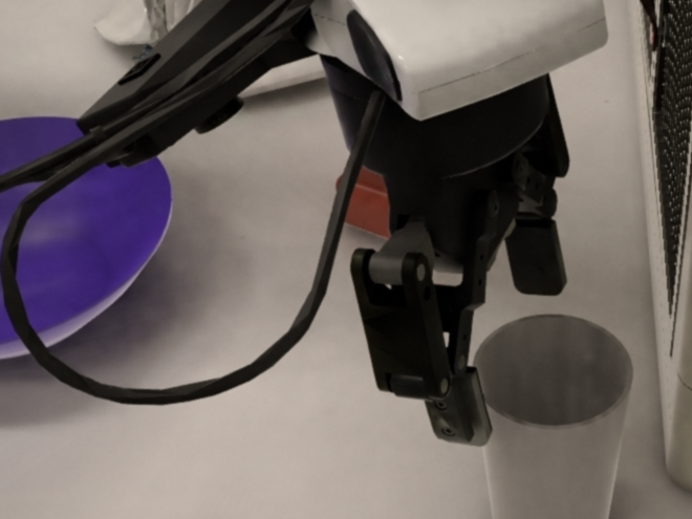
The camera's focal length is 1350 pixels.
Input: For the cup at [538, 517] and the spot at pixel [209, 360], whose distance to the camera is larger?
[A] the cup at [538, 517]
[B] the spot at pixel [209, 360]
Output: [B]
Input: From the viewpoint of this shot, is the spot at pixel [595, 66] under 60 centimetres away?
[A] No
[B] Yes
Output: [A]
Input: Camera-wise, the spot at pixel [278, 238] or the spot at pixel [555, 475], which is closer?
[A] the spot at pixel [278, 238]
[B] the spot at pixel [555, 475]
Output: [B]
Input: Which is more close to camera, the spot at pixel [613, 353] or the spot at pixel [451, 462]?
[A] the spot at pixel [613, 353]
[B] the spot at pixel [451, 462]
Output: [A]
